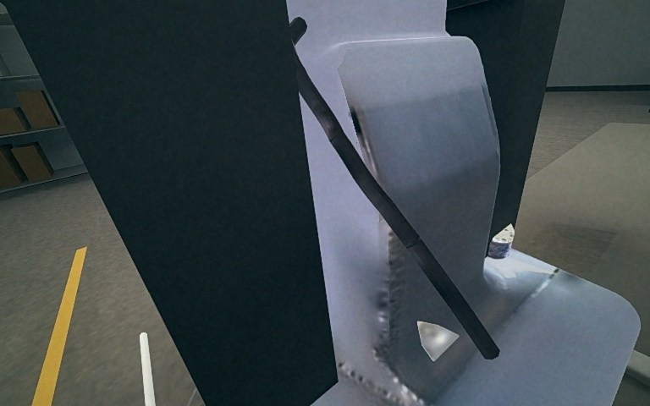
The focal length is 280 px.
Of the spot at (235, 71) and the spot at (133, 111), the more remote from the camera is the spot at (235, 71).
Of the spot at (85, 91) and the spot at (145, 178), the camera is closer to the spot at (85, 91).
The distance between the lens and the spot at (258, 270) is 237 mm.
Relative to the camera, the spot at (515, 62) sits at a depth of 394 mm.
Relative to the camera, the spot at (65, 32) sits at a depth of 131 mm.
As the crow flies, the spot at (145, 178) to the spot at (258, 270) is 113 mm.
